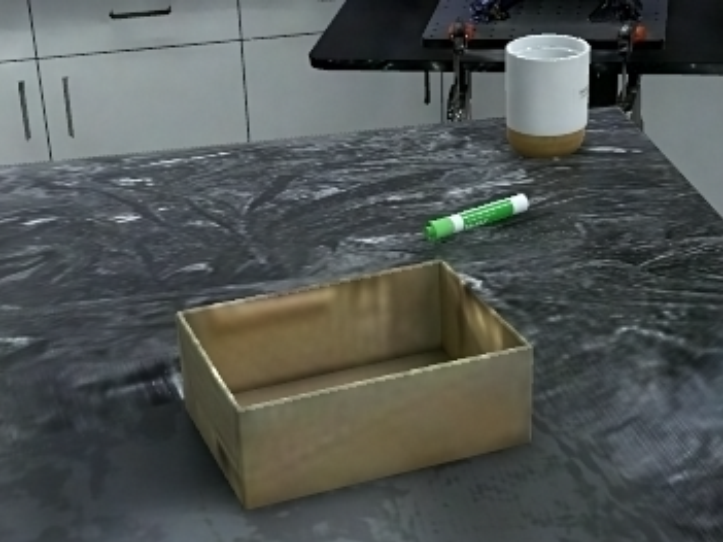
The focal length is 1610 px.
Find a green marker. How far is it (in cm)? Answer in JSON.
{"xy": [462, 221], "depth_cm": 156.0}
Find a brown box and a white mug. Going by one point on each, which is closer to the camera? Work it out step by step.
Brown box: at (347, 390), depth ≈ 114.4 cm
White mug: at (536, 64), depth ≈ 166.4 cm
Comparison: 114.4 < 166.4
Closer: brown box
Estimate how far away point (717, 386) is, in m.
1.283
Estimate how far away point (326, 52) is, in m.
2.069
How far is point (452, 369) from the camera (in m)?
1.167
